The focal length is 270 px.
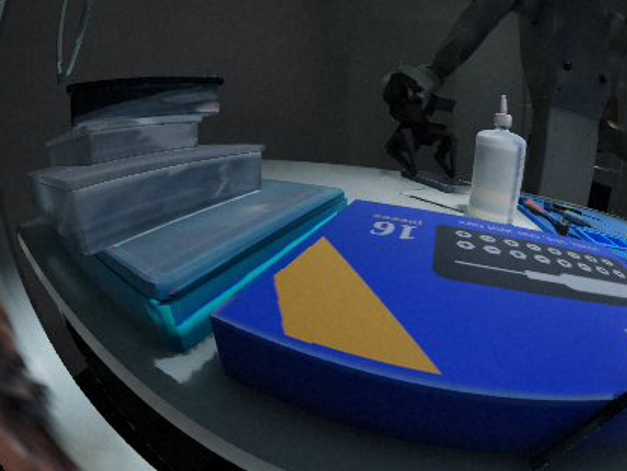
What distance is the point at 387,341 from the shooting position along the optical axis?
64 millimetres

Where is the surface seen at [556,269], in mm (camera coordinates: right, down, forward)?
(118, 17, 95)

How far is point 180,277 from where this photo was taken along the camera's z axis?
86 mm

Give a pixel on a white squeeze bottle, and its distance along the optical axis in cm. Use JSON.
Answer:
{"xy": [503, 181], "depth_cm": 22.8}

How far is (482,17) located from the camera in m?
0.52

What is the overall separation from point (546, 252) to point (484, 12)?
0.87 meters

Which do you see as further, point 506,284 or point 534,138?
point 534,138

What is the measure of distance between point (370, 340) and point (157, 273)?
0.07m

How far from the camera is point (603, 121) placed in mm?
520

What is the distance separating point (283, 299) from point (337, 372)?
30mm

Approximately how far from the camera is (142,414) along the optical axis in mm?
377

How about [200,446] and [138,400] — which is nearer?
[138,400]

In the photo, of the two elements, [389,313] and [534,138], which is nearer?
[389,313]

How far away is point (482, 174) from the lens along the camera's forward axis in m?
0.24

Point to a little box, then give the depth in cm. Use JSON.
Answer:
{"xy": [103, 106], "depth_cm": 11.6}

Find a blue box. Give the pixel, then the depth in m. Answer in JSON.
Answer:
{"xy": [414, 360], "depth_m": 0.058}

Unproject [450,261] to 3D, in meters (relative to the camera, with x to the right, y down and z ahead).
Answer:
(0.058, 0.011, 0.106)

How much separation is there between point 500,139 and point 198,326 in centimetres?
29.0

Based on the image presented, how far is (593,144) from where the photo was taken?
1.453 feet

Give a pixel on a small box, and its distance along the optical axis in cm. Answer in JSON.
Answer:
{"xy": [97, 142], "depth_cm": 11.7}

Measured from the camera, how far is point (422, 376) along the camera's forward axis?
0.05 metres
